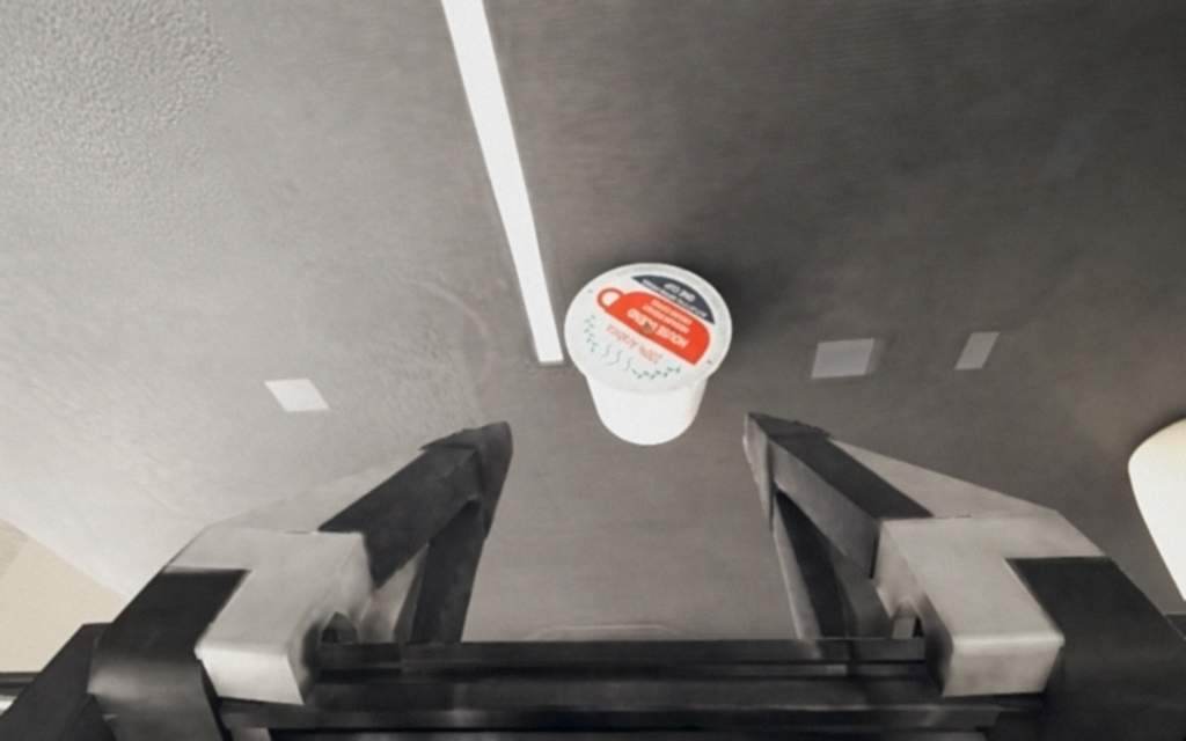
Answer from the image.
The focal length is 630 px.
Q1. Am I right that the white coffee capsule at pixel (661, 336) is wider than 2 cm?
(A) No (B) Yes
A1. (B) Yes

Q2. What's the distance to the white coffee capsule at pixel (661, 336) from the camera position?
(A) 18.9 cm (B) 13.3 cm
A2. (A) 18.9 cm

